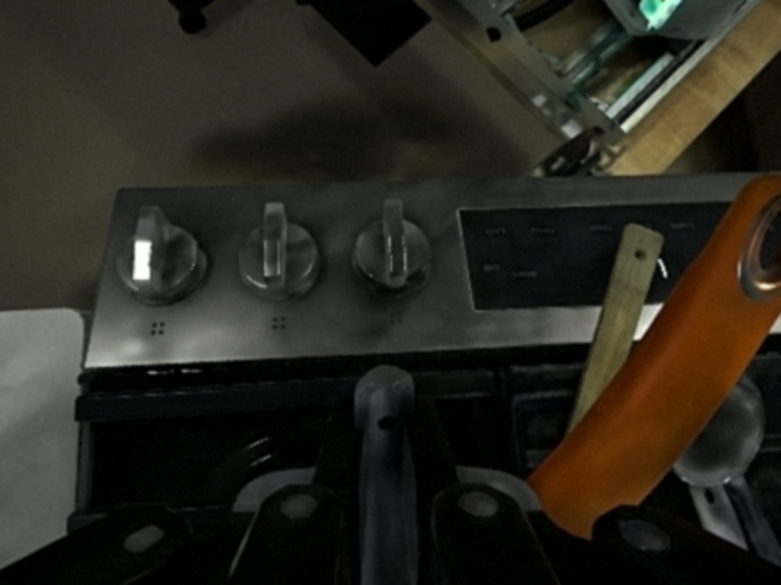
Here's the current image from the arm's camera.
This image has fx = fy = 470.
To fit around the range knob near (156, 278), the fingers should spread 53mm.
The actual distance between the orange-handled dark saucepan near (648, 398) and the range knob near (156, 278) is close to 264mm.
